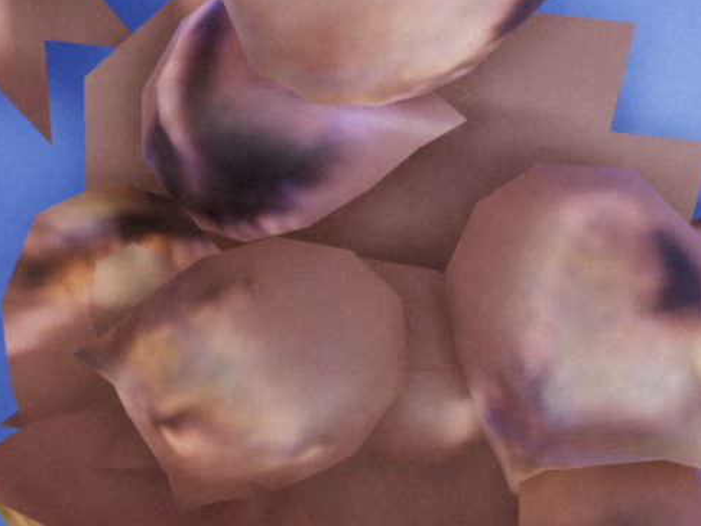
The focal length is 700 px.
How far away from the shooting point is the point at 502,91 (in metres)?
0.078

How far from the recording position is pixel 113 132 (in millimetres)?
77

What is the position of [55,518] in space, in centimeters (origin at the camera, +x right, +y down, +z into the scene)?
(-3.1, 2.7, 6.9)

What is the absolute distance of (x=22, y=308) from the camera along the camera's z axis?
2.98 inches

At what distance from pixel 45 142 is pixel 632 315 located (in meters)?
0.073

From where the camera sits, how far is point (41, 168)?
0.297 feet

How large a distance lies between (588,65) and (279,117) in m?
0.035

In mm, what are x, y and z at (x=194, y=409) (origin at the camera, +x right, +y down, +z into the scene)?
(-15, 14, 63)

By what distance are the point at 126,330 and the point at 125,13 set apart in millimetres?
40

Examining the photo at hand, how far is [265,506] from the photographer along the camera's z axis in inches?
2.66

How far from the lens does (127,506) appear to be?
0.247 feet

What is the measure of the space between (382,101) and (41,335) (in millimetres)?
47

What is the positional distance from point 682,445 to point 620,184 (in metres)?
0.025

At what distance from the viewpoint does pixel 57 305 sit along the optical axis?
0.260 feet

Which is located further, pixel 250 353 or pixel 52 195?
pixel 52 195

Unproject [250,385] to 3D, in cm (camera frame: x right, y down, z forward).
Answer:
(-0.9, 1.1, 6.2)

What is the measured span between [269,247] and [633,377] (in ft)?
0.115

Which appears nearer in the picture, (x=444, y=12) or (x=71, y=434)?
(x=444, y=12)

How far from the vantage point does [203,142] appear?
0.067m

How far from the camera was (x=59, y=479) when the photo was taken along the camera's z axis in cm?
7.3
